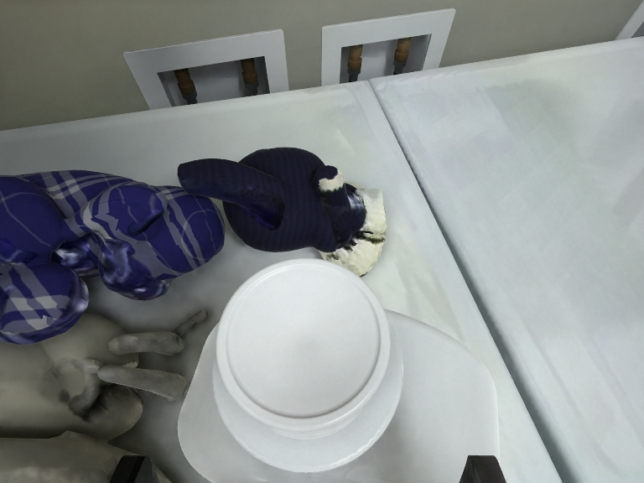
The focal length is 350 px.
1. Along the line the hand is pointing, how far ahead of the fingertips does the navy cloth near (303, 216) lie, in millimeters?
272 millimeters
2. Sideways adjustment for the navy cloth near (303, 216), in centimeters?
left: 1.6 centimeters
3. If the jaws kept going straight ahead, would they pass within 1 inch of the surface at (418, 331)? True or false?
false
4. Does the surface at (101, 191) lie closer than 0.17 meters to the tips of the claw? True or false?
false
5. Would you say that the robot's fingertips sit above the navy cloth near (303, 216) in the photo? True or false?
false
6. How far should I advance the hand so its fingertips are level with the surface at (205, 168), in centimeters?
26.4 centimeters
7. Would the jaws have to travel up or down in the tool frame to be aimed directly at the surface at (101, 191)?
down
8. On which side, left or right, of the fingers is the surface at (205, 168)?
left
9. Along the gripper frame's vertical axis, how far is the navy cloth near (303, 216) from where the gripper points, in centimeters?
down: 4.8 centimeters
